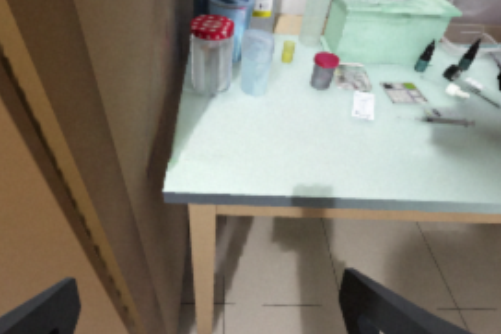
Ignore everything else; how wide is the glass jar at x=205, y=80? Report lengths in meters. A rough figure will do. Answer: about 0.07m
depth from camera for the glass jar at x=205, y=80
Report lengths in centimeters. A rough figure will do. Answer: about 59cm
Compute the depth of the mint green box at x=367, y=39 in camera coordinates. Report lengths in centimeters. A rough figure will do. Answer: about 69cm
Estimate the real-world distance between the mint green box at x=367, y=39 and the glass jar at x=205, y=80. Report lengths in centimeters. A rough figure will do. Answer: about 37cm
